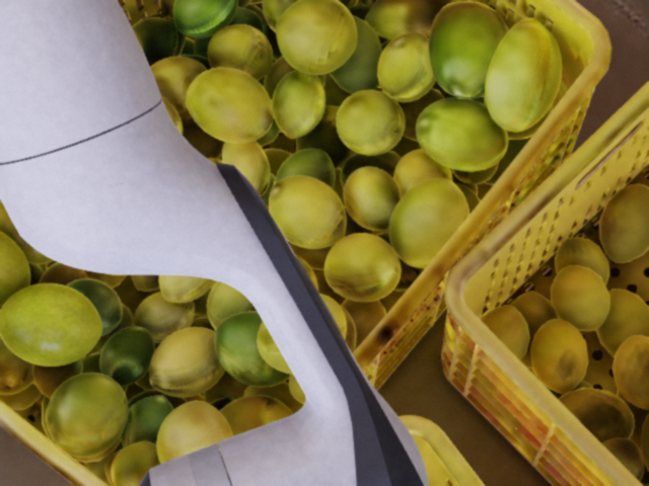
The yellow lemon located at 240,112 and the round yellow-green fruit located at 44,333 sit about 0.2 meters from each other.
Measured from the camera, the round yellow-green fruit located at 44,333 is 1.7 meters away.
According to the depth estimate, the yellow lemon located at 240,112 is 1.8 meters from the camera.
